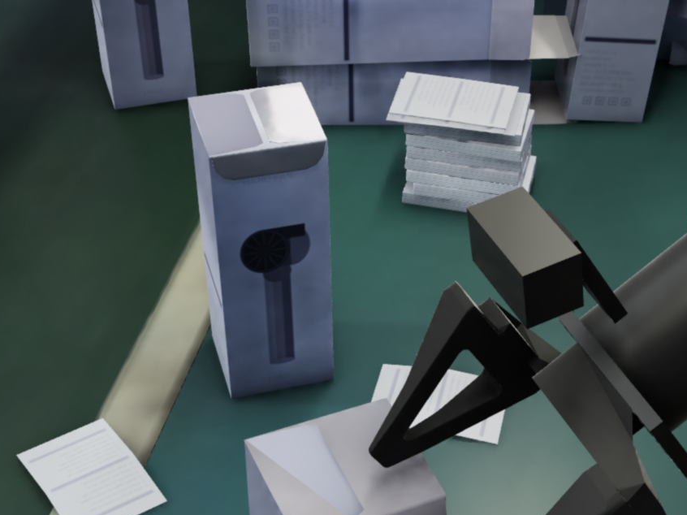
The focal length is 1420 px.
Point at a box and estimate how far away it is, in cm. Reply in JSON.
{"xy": [285, 138], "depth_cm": 79.0}
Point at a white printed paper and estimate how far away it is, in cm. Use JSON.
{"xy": [473, 106], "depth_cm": 101.7}
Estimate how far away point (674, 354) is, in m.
0.525
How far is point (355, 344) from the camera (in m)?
0.943
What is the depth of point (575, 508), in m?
0.502
